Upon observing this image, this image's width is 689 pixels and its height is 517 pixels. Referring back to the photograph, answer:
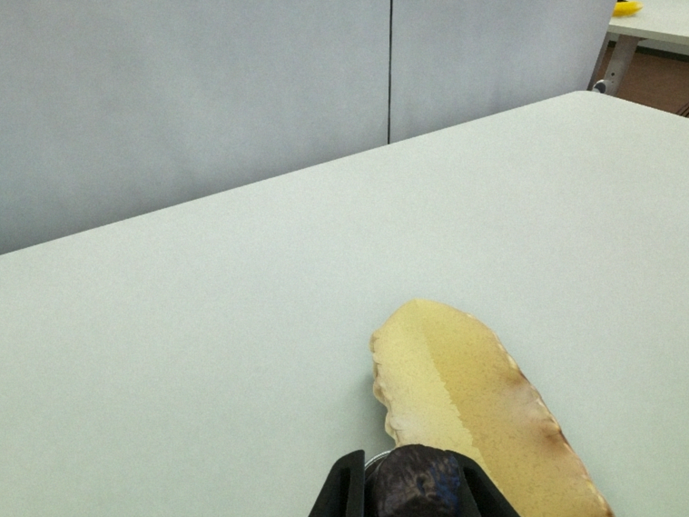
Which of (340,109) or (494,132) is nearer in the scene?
(340,109)

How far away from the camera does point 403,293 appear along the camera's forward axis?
26.3 centimetres

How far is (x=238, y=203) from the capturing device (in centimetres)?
36.5

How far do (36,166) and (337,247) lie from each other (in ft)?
0.756

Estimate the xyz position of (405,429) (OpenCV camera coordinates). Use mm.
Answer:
(25, 67, 148)

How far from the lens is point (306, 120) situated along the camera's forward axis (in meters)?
0.385

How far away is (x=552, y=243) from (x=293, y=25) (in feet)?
0.937

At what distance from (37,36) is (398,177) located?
0.289 meters

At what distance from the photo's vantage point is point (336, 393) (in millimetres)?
209

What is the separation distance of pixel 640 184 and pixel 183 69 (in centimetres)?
43.2

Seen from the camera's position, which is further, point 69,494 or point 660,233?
point 660,233

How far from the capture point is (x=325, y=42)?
1.153ft

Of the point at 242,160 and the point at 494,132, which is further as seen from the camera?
the point at 494,132

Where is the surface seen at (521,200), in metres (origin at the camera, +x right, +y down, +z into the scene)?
(0.168, -0.055, 0.345)

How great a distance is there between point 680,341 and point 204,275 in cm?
32.1

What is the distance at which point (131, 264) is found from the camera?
30.4cm

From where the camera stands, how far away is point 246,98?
346mm

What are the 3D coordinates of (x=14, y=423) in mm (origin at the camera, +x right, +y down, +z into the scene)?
(-169, 85, 211)

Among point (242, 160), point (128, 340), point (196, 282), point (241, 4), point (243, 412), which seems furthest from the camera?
point (242, 160)

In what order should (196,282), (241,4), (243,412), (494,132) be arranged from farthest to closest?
(494,132) > (241,4) > (196,282) > (243,412)

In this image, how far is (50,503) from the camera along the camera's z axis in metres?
0.180

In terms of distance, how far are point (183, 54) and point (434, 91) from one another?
271mm

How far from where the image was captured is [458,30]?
1.351ft
